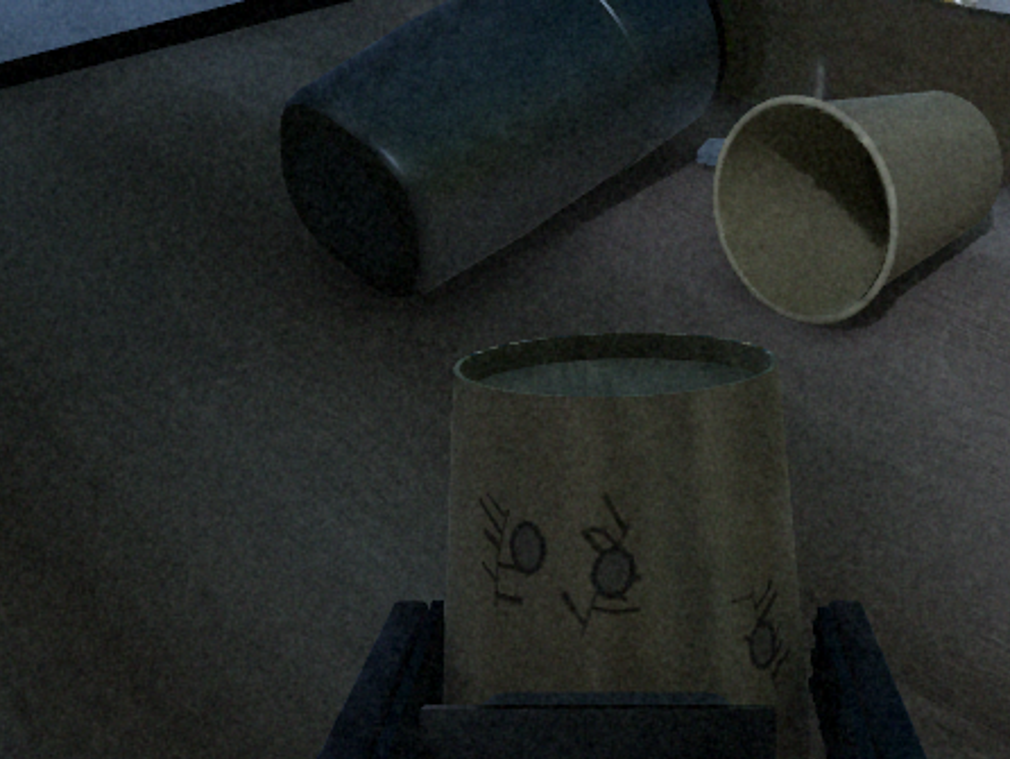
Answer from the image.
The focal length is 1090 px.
Measured from the camera, the paper cup at pixel (x=805, y=175) is 0.394 m away.
The width across the paper cup at pixel (x=805, y=175) works out to 0.068 m.
Measured in 3D, the distance from the metallic tumbler at pixel (x=413, y=195) to the paper cup at pixel (x=805, y=175) is 0.143 m.
Taking its longest dimension, the paper cup at pixel (x=805, y=175) measures about 0.099 m.
The z-distance from the camera to the metallic tumbler is 0.334 m.
